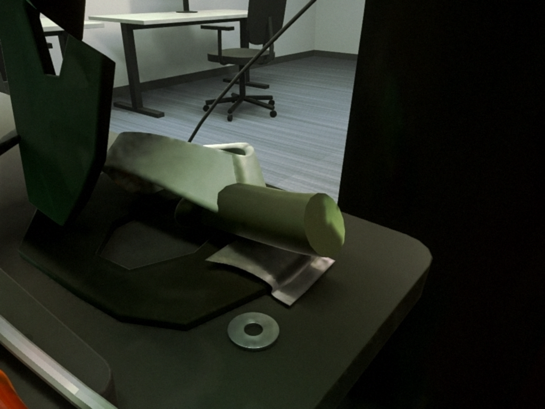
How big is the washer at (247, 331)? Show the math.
Actual span ≈ 1.9 cm
Opposite edges: (227, 331), (279, 331)
Span in the image = 279 - 227 = 52 px
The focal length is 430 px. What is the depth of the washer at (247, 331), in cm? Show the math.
Depth = focal length * actual span / span in the image = 430 * 1.9 / 52 = 15.7 cm
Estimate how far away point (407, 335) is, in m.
0.745
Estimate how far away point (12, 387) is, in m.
0.117
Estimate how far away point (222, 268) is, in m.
0.188
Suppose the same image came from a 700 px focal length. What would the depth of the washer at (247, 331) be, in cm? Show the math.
Depth = focal length * actual span / span in the image = 700 * 1.9 / 52 = 25.6 cm
